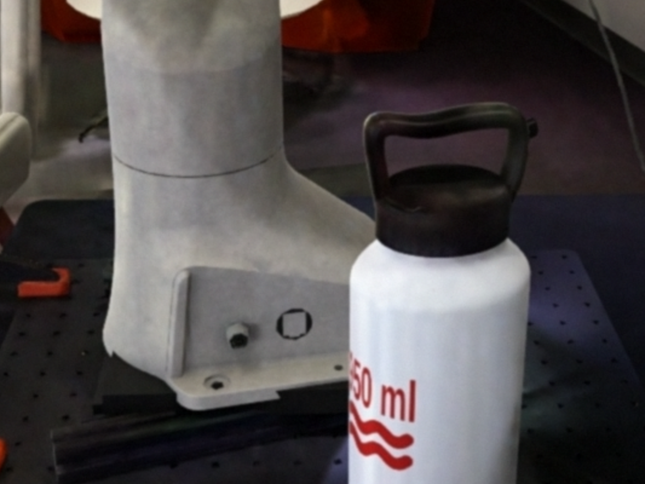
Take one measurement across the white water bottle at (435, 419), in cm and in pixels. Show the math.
True span ≈ 8.7 cm
Edge pixels: (348, 419), (520, 420)
Apparent span = √((520 − 348)² + (420 − 419)²) = 172 px
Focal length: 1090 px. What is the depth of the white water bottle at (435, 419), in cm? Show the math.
Depth = focal length × true span ÷ apparent span = 1090 × 8.7 ÷ 172 = 55.1 cm
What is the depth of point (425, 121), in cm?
51.1
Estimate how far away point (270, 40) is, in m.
0.657
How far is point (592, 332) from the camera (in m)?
0.820
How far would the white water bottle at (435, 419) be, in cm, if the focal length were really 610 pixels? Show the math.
Depth = focal length × true span ÷ apparent span = 610 × 8.7 ÷ 172 = 30.9 cm
